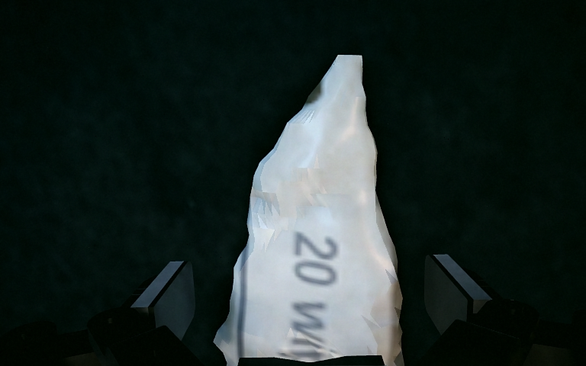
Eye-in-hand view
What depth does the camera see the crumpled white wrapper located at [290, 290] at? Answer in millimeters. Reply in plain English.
Roughly 151 millimeters from the viewpoint.
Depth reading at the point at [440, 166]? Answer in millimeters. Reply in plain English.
The camera is 156 millimeters from the point at [440, 166].
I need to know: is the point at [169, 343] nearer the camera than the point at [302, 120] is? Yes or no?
yes
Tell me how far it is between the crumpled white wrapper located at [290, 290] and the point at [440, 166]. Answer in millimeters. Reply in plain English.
Just about 77 millimeters.
